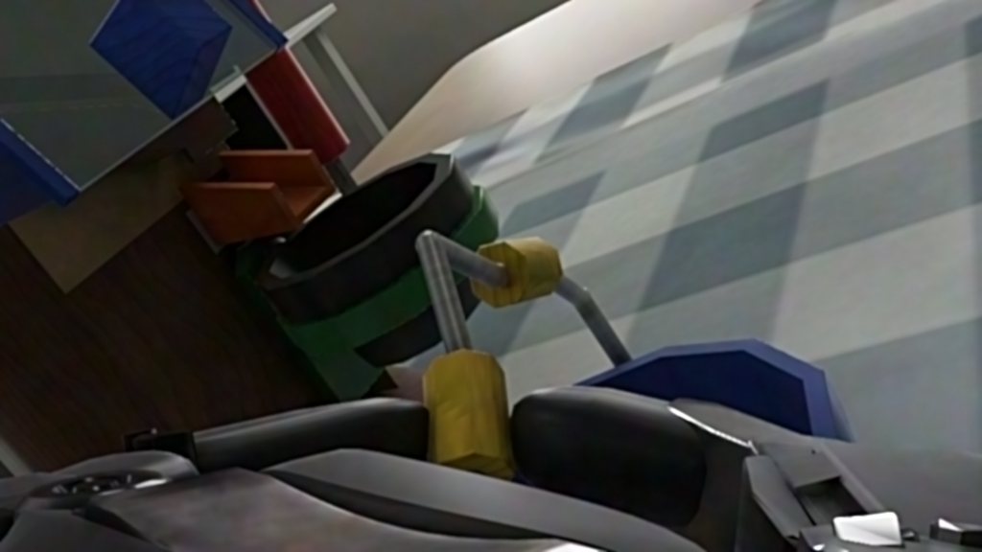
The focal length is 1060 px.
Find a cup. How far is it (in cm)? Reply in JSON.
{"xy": [383, 240], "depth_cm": 26.9}
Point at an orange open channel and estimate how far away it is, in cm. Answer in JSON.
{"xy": [297, 192], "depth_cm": 31.1}
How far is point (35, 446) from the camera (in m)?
0.30
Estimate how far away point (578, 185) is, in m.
0.50
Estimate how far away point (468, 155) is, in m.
0.67
